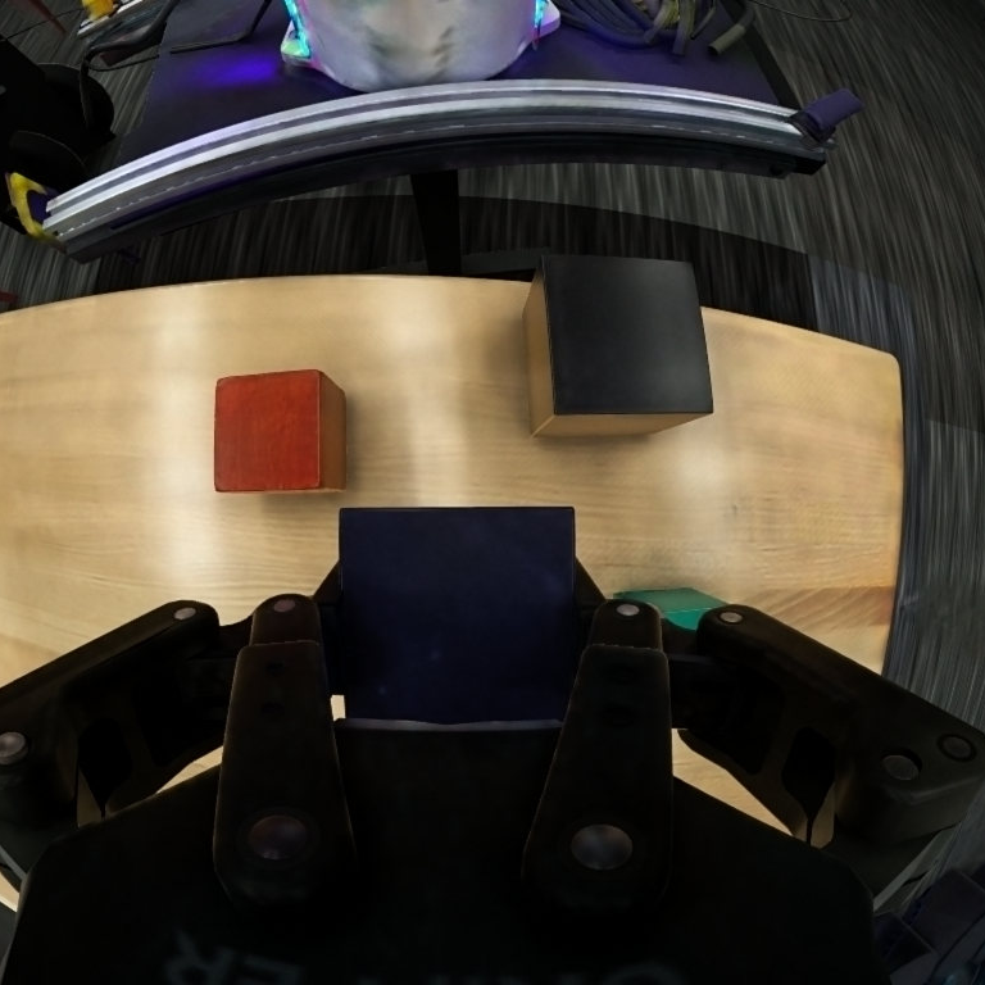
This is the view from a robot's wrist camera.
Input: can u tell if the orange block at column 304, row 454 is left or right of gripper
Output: Left.
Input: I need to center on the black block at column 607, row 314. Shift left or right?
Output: Right.
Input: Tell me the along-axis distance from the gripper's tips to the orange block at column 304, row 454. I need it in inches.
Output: 3 inches.
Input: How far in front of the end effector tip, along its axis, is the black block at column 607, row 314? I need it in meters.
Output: 0.07 meters.
